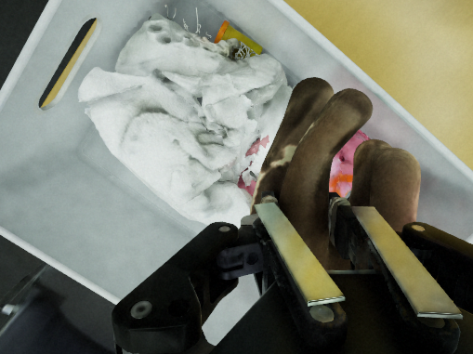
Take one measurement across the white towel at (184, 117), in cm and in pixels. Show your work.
Real span ~ 17.8 cm
Opposite edges: (143, 182), (236, 39)
Apparent span = sqrt((236 - 143)**2 + (182 - 39)**2) = 171 px
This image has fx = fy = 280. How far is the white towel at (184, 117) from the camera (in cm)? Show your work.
Distance from the camera = focal length * real span / apparent span = 280 * 17.8 / 171 = 29.1 cm
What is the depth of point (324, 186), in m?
0.146
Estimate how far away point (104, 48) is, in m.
0.279
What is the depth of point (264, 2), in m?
0.203
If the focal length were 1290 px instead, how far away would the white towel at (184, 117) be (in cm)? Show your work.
Distance from the camera = focal length * real span / apparent span = 1290 * 17.8 / 171 = 134.3 cm
